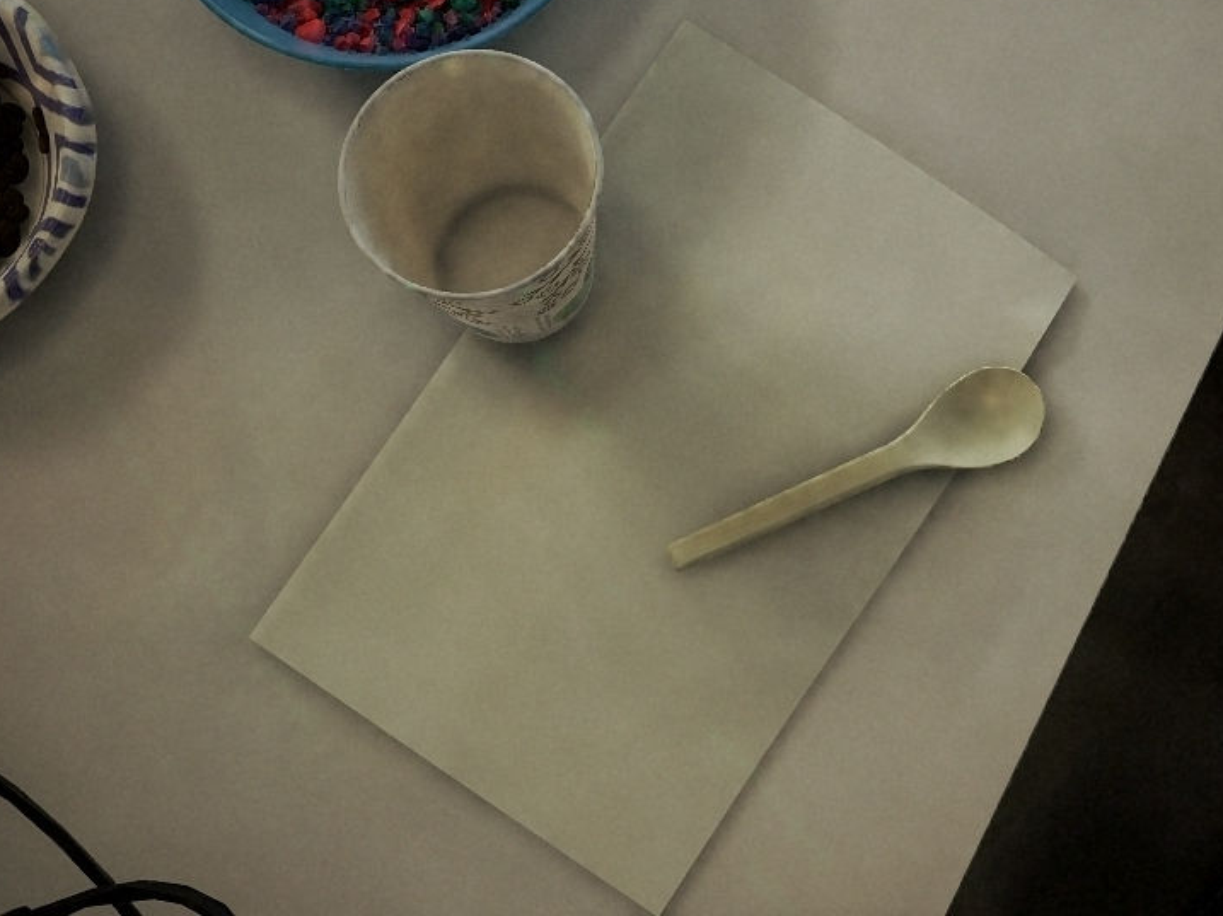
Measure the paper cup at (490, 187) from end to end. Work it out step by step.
Actual size ≈ 9.4 cm
Endpoints: (363, 107), (595, 253)
Size in pixels = √((595 − 363)² + (253 − 107)²) = 274 px
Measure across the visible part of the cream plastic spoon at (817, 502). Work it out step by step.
Actual size ≈ 14.6 cm
Endpoints: (681, 571), (1040, 391)
Size in pixels = √((1040 − 681)² + (571 − 391)²) = 402 px
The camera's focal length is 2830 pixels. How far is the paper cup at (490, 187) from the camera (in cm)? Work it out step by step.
Depth = focal length × actual size ÷ size in pixels = 2830 × 9.4 ÷ 274 = 97.1 cm
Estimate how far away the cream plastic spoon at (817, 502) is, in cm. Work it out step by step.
Depth = focal length × actual size ÷ size in pixels = 2830 × 14.6 ÷ 402 = 102.8 cm
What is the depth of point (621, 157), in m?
1.061
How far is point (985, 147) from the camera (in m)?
1.066
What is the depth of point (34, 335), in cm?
104.9
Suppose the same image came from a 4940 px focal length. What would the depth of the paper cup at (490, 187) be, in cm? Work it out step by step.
Depth = focal length × actual size ÷ size in pixels = 4940 × 9.4 ÷ 274 = 169.5 cm
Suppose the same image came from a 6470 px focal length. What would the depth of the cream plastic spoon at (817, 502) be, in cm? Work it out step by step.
Depth = focal length × actual size ÷ size in pixels = 6470 × 14.6 ÷ 402 = 235.0 cm
